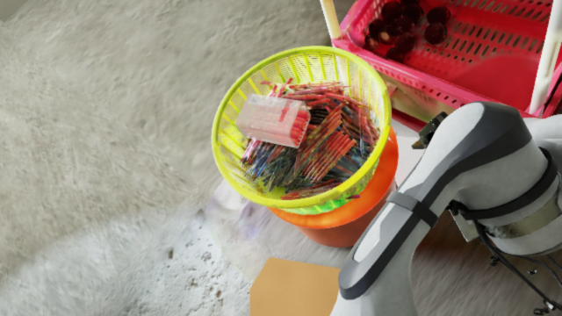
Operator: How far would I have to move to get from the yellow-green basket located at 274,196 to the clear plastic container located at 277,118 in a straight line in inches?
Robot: 8.0
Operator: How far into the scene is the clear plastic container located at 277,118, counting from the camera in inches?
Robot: 41.3
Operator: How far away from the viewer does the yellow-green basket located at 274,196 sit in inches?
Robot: 44.5
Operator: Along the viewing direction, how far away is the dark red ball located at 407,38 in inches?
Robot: 46.2
